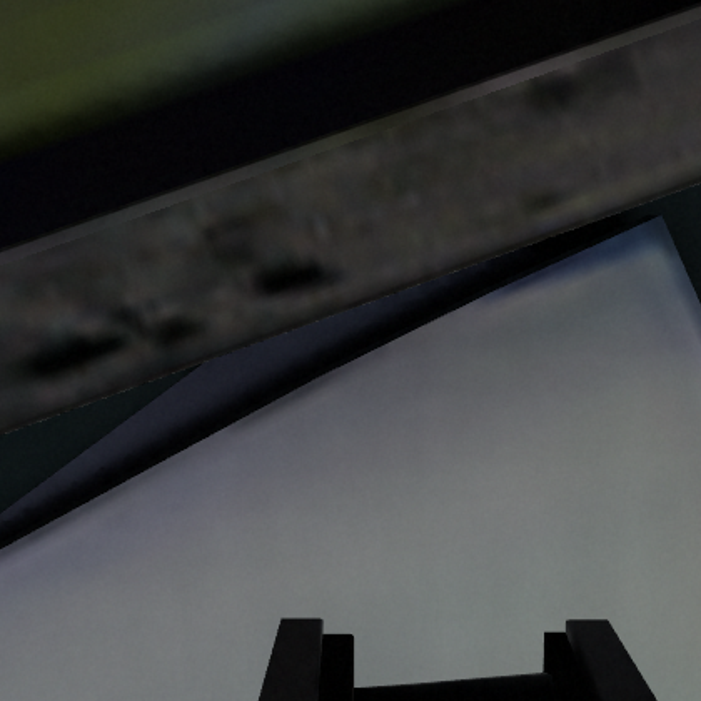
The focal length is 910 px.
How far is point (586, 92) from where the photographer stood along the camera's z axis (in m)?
0.136

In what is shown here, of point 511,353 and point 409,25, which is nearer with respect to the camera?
point 511,353

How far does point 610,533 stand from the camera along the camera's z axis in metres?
0.184

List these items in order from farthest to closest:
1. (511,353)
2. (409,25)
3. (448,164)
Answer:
(409,25)
(511,353)
(448,164)

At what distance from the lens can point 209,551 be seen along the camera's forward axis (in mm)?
181

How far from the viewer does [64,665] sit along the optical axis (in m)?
0.183

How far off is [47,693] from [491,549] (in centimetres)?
8.9

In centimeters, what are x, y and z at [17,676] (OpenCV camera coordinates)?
(-6.3, 6.1, 18.3)

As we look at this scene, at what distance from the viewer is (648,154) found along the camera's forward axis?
0.455 feet

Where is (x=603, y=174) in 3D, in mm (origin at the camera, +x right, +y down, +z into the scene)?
(39, -27, 139)

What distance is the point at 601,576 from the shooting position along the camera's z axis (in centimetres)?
18.5

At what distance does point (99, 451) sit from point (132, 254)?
6.5cm

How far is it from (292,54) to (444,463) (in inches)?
4.95

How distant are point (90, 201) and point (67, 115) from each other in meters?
0.024

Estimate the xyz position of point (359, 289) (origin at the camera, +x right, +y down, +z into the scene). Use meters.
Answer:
(0.001, -0.010, 0.140)

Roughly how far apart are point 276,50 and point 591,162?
5.16 inches

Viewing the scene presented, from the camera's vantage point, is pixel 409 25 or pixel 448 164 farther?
pixel 409 25

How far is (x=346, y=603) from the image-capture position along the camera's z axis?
0.183 m

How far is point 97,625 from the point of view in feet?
0.598

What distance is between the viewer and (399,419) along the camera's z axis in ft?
0.584

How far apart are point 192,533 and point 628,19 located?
18.0cm

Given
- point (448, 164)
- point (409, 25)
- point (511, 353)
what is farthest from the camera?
point (409, 25)
